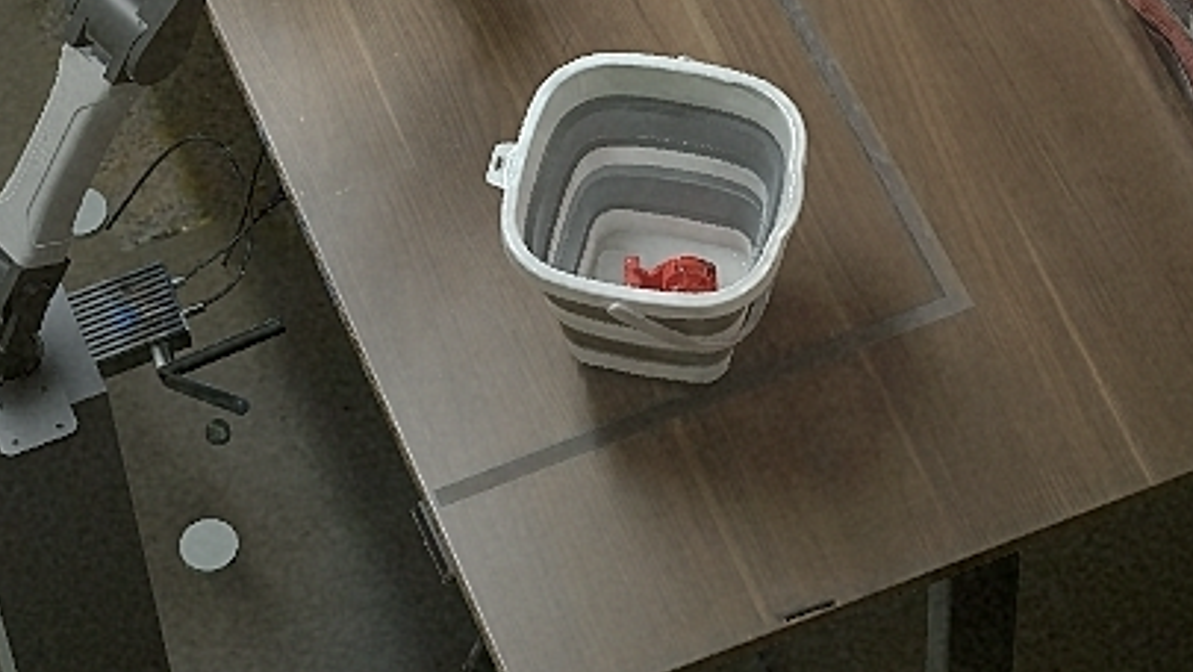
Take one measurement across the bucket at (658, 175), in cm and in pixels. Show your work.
Physical span ~ 27.6 cm
Opposite edges: (586, 361), (688, 56)
Apparent span = sqrt((688 - 586)**2 + (361 - 56)**2) = 322 px
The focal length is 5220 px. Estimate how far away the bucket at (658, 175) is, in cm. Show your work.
Distance from the camera = focal length * physical span / apparent span = 5220 * 27.6 / 322 = 447.4 cm
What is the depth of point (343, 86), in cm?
461.5
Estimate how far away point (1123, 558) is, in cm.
528.0
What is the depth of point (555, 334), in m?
4.460
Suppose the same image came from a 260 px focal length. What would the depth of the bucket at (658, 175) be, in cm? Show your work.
Distance from the camera = focal length * physical span / apparent span = 260 * 27.6 / 322 = 22.3 cm
